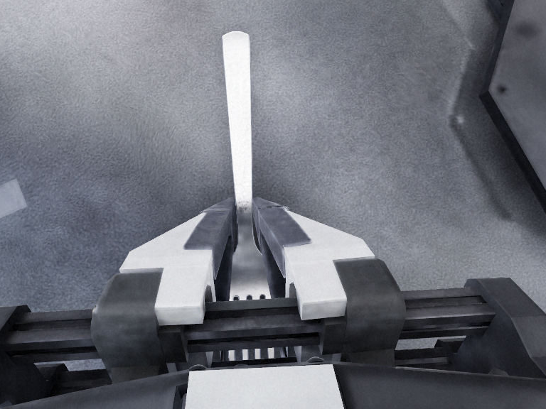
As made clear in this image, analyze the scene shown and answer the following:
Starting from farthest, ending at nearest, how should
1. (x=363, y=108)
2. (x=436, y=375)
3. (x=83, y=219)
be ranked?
(x=363, y=108), (x=83, y=219), (x=436, y=375)

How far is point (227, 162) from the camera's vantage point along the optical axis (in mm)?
193

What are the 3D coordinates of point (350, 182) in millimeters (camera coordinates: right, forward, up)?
(47, 197, 14)

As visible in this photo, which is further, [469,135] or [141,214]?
[469,135]

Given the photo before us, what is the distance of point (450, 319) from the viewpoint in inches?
3.39

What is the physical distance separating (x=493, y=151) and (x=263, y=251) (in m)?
0.167

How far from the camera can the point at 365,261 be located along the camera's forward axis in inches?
3.47

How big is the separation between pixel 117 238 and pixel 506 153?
0.247 metres

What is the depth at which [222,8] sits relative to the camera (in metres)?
0.205

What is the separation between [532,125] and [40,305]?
0.962ft

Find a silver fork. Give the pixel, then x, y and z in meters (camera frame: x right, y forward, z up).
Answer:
[239,108], at (-0.019, 0.171, 0.053)

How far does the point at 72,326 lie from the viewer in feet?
0.270

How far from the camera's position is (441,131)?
0.206 metres

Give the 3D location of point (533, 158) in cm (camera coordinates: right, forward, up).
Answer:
(13.8, 17.5, 2.4)

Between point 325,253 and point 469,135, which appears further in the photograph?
point 469,135

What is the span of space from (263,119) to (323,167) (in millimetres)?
48

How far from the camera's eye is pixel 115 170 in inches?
7.35

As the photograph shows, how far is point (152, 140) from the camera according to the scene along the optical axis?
191 millimetres
